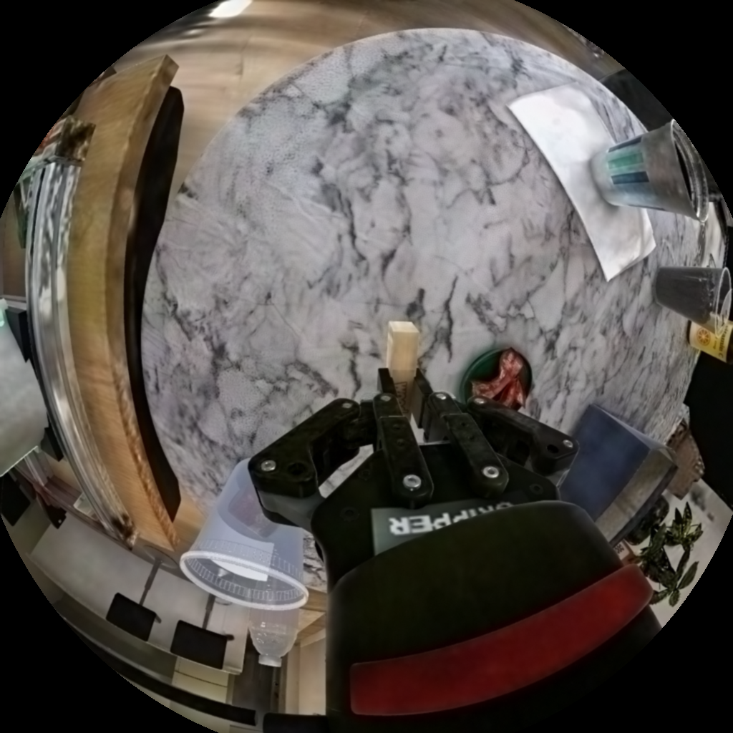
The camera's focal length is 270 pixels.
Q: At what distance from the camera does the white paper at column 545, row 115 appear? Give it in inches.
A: 5.8
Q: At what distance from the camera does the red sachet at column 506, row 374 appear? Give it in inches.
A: 9.3
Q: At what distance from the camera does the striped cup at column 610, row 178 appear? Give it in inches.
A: 5.8
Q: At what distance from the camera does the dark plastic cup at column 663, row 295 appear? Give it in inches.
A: 8.2
